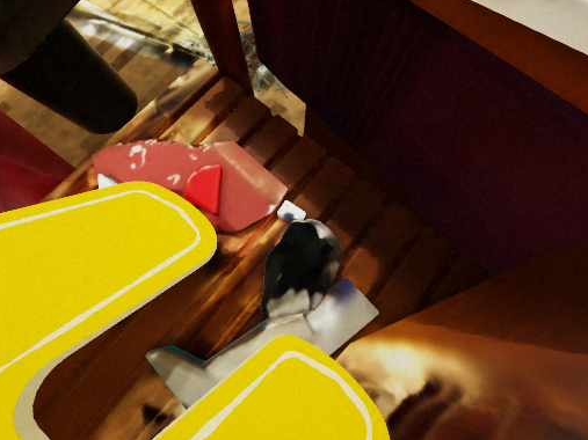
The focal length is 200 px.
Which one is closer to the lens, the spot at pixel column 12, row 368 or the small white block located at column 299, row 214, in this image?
the spot at pixel column 12, row 368
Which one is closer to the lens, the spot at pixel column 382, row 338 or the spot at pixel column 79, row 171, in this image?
the spot at pixel column 382, row 338
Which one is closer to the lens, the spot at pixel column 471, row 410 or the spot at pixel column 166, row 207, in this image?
the spot at pixel column 471, row 410
